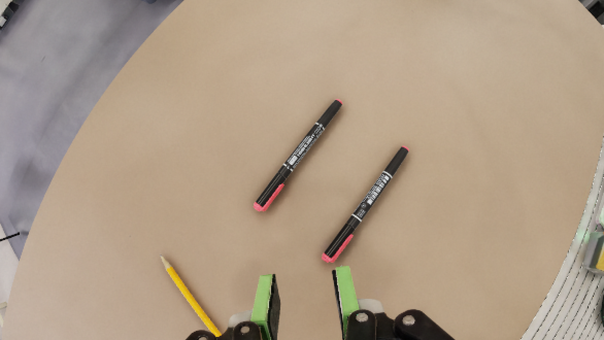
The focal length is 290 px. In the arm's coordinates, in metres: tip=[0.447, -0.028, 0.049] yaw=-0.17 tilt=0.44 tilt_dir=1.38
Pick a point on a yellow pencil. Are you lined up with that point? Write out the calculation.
Yellow pencil: pixel (169, 267)
Spot straight below the gripper: (309, 260)
Error right in the picture ≈ -0.142 m
Error up in the picture ≈ 0.005 m (measured in the arm's xy plane; from this camera angle, the point appears below the landing spot)
Picture right, in the arm's axes = (cos(yaw), sin(yaw)) = (cos(-0.17), sin(-0.17)) = (0.986, -0.169)
Picture up, in the arm's axes = (-sin(yaw), cos(yaw)) = (0.169, 0.986)
Move = error right * picture right + error up * picture up = -0.142 * (0.986, -0.169) + 0.005 * (0.169, 0.986) = (-0.139, 0.029) m
Target = tip + move = (0.447, -0.028) + (-0.139, 0.029) = (0.308, 0.001) m
Distance to move = sqrt((-0.139)^2 + 0.029^2) = 0.142 m
Lined up (within 0.02 m)? 0.142 >= 0.02, so no
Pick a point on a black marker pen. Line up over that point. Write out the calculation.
Black marker pen: pixel (363, 209)
Spot straight below the gripper: (309, 260)
Error right in the picture ≈ 0.055 m
Error up in the picture ≈ 0.041 m
Picture right, in the arm's axes = (cos(yaw), sin(yaw)) = (cos(-0.17), sin(-0.17)) = (0.986, -0.169)
Picture up, in the arm's axes = (-sin(yaw), cos(yaw)) = (0.169, 0.986)
Move = error right * picture right + error up * picture up = 0.055 * (0.986, -0.169) + 0.041 * (0.169, 0.986) = (0.061, 0.031) m
Target = tip + move = (0.447, -0.028) + (0.061, 0.031) = (0.508, 0.003) m
Distance to move = sqrt(0.061^2 + 0.031^2) = 0.068 m
Lined up before moving (within 0.02 m)? 0.068 >= 0.02, so no
